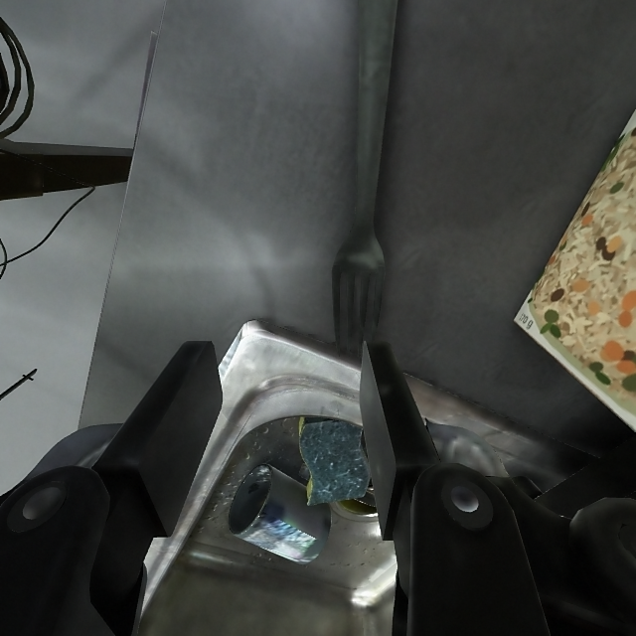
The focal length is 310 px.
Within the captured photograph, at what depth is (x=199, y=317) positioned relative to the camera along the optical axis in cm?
14.9

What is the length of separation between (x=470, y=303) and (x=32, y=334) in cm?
152.4

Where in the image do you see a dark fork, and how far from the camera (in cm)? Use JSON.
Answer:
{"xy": [371, 99], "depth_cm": 10.2}

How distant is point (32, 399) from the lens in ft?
4.26

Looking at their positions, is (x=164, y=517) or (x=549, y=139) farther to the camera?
(x=549, y=139)

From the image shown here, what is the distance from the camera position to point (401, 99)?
0.11 m

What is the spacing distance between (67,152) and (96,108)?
389 mm

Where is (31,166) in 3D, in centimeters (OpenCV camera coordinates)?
(-45.5, -24.1, 48.5)

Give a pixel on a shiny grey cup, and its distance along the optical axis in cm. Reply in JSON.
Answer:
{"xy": [274, 508], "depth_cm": 32.3}

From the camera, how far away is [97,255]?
101.1cm

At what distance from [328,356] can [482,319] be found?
0.08 metres

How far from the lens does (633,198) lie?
0.10 metres

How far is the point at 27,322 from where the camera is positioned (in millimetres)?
1124

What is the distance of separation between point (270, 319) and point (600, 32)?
15.8 cm

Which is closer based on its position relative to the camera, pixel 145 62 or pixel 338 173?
pixel 338 173

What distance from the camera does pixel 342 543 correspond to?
475 millimetres

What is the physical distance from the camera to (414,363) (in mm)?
163

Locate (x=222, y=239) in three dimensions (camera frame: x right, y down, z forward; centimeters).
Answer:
(-4.1, -3.3, 13.1)

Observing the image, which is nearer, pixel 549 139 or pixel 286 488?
pixel 549 139
